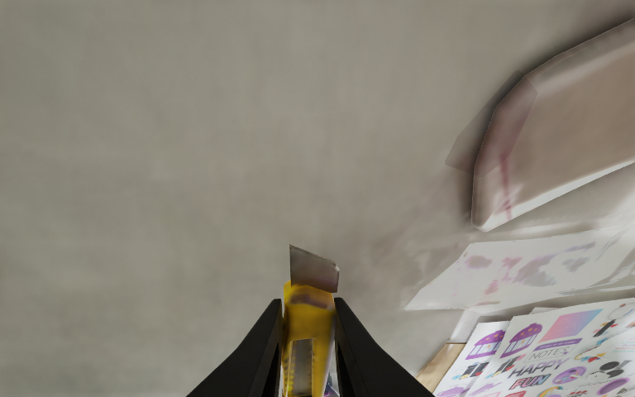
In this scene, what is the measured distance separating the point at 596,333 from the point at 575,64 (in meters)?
0.27

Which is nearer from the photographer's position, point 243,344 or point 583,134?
point 243,344

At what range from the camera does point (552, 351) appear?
0.25 m

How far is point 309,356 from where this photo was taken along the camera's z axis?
0.11 meters

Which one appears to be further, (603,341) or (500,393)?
(500,393)

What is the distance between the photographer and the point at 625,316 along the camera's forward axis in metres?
0.23

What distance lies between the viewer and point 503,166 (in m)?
0.12

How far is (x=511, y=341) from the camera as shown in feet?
0.69

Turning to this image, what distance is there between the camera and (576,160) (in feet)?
0.42

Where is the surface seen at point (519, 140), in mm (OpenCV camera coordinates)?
(87, -25, 117)

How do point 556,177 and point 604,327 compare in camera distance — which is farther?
point 604,327

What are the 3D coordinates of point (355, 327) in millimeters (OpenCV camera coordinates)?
(11, 38, 80)

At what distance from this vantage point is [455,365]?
233mm

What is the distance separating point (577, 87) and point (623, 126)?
0.127 feet

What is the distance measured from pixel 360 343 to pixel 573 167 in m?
0.14

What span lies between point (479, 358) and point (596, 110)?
20.9 centimetres

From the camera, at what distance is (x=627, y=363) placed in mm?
286
